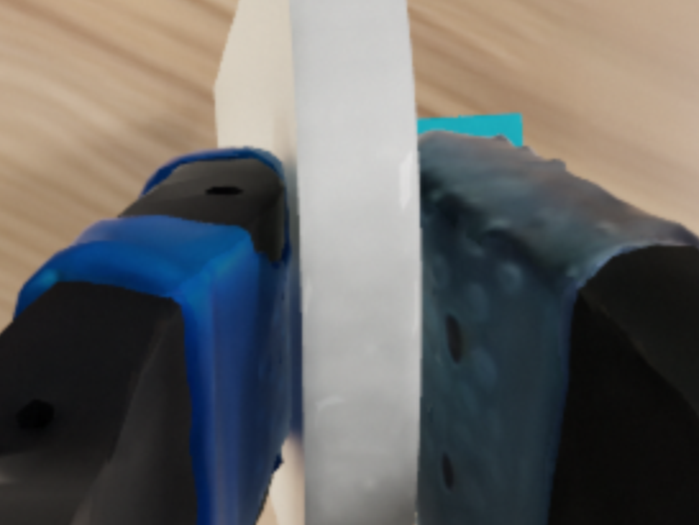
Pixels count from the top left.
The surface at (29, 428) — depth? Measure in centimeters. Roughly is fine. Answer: 8 cm
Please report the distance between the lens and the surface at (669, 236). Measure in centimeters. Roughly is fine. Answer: 9 cm
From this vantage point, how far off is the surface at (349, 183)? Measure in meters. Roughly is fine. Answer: 0.09 m
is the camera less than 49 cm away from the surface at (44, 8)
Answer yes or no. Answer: yes
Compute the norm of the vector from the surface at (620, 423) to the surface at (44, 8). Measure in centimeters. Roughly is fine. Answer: 18 cm
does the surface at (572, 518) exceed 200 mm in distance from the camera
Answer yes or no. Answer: no
